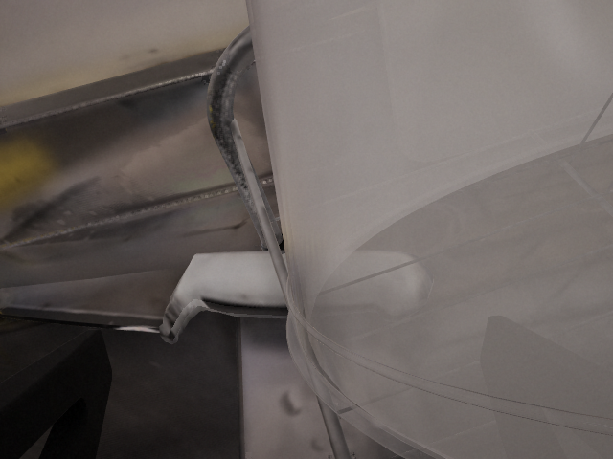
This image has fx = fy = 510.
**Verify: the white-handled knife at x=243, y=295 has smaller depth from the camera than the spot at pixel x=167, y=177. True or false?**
true

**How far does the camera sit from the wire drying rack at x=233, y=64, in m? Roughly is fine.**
Close to 0.24 m.

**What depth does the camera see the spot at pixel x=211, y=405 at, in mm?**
418 mm.

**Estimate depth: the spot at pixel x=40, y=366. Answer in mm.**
Depth: 90 mm.

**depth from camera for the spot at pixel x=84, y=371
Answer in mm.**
102 mm, roughly.

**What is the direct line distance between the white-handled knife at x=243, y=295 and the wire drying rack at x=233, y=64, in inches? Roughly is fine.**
Just about 5 in.

